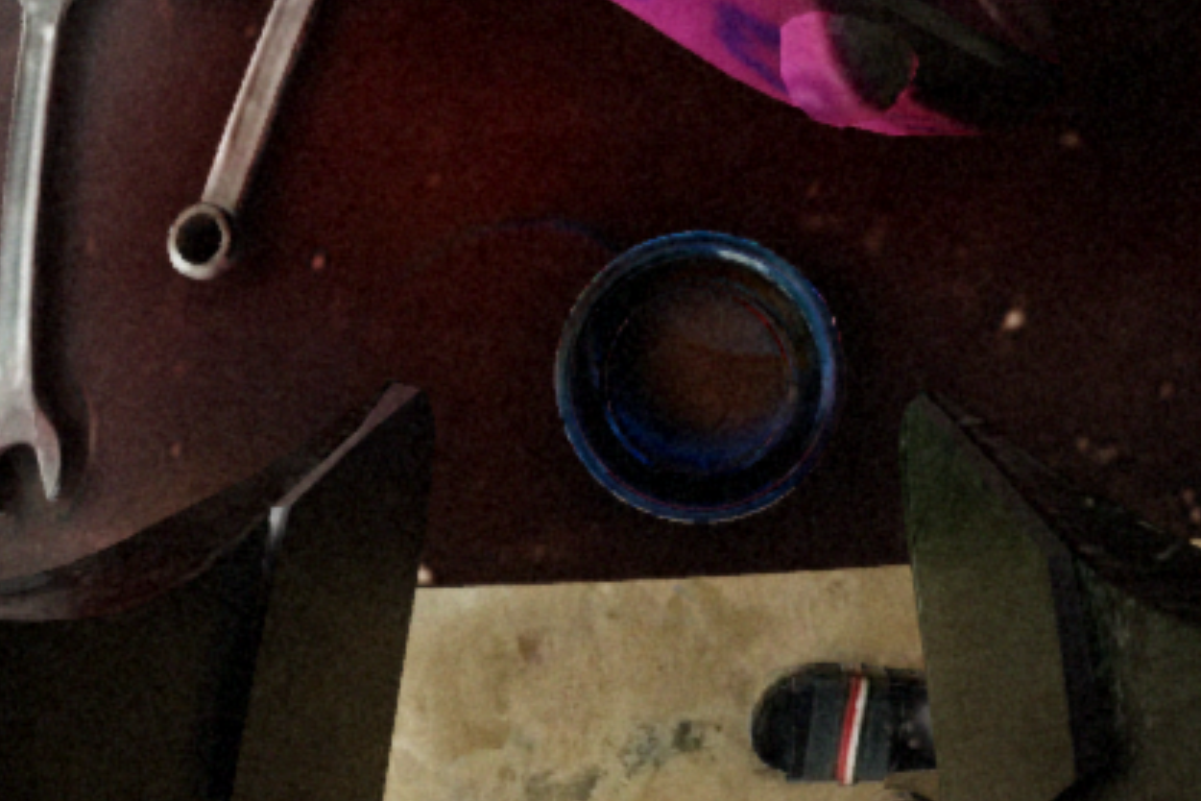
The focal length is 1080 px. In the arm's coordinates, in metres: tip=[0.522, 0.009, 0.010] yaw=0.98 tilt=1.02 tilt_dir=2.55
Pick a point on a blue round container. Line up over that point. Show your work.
Blue round container: pixel (704, 396)
Spot straight below the gripper: (661, 388)
Error right in the picture ≈ 0.006 m
Error up in the picture ≈ -0.001 m
Picture right, in the arm's axes = (cos(yaw), sin(yaw)) = (cos(0.98), sin(0.98)) = (0.557, 0.830)
Picture up, in the arm's axes = (-sin(yaw), cos(yaw)) = (-0.830, 0.557)
Move = error right * picture right + error up * picture up = 0.006 * (0.557, 0.830) + (-0.001) * (-0.830, 0.557) = (0.004, 0.004) m
Goal = tip + move = (0.522, 0.009) + (0.004, 0.004) = (0.526, 0.013) m
Length of the move = sqrt(0.004^2 + 0.004^2) = 0.006 m
Lined up to begin with (within 0.02 m)? 0.006 < 0.02, so yes
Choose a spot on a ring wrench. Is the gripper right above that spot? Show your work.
Ring wrench: pixel (286, 44)
Spot straight below the gripper: (661, 388)
Error right in the picture ≈ -0.065 m
Error up in the picture ≈ 0.059 m
Picture right, in the arm's axes = (cos(yaw), sin(yaw)) = (cos(0.98), sin(0.98)) = (0.557, 0.830)
Picture up, in the arm's axes = (-sin(yaw), cos(yaw)) = (-0.830, 0.557)
Move = error right * picture right + error up * picture up = -0.065 * (0.557, 0.830) + 0.059 * (-0.830, 0.557) = (-0.085, -0.021) m
Goal = tip + move = (0.522, 0.009) + (-0.085, -0.021) = (0.437, -0.012) m
Length of the move = sqrt((-0.085)^2 + (-0.021)^2) = 0.088 m
Lined up (within 0.02 m)? 0.088 >= 0.02, so no
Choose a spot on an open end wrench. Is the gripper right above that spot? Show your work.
Open end wrench: pixel (12, 381)
Spot straight below the gripper: (661, 388)
Error right in the picture ≈ -0.116 m
Error up in the picture ≈ 0.001 m
Picture right, in the arm's axes = (cos(yaw), sin(yaw)) = (cos(0.98), sin(0.98)) = (0.557, 0.830)
Picture up, in the arm's axes = (-sin(yaw), cos(yaw)) = (-0.830, 0.557)
Move = error right * picture right + error up * picture up = -0.116 * (0.557, 0.830) + 0.001 * (-0.830, 0.557) = (-0.065, -0.096) m
Goal = tip + move = (0.522, 0.009) + (-0.065, -0.096) = (0.457, -0.087) m
Length of the move = sqrt((-0.065)^2 + (-0.096)^2) = 0.116 m
Lined up (within 0.02 m)? 0.116 >= 0.02, so no
